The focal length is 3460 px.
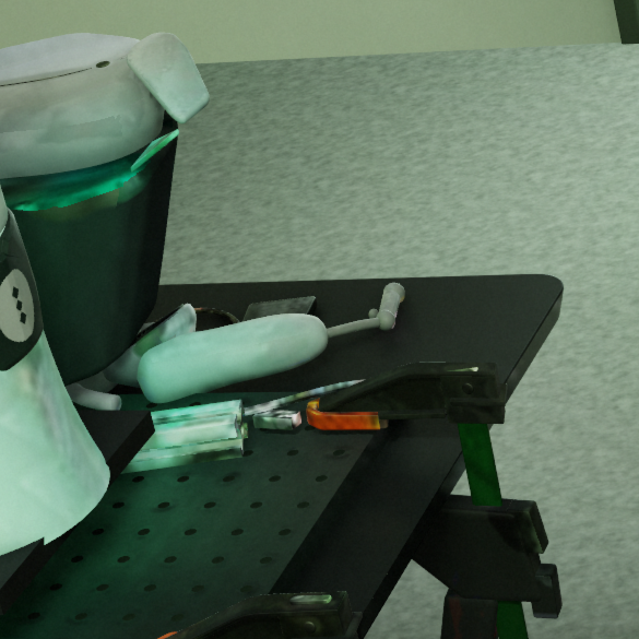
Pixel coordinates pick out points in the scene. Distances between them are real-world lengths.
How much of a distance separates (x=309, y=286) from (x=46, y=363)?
1.050ft

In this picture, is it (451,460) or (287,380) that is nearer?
(451,460)

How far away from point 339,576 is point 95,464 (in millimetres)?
131

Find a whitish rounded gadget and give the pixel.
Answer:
[213,358]

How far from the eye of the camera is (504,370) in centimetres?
178.7

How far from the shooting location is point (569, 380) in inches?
136.80

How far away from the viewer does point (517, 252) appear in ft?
12.38

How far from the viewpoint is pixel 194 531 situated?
167.8cm

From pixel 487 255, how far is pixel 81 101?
203.8 cm

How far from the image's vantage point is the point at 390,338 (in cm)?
185.0

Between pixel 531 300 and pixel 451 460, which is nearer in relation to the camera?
pixel 451 460

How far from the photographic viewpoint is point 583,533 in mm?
3194

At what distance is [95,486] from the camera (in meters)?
1.65

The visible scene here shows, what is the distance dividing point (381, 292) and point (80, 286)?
0.21 m

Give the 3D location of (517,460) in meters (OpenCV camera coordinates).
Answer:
(0.191, 0.136, 3.348)

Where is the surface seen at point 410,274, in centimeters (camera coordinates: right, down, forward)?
(9.9, -4.9, 378.0)

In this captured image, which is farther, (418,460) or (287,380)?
(287,380)

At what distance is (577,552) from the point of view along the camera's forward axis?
3.17 metres
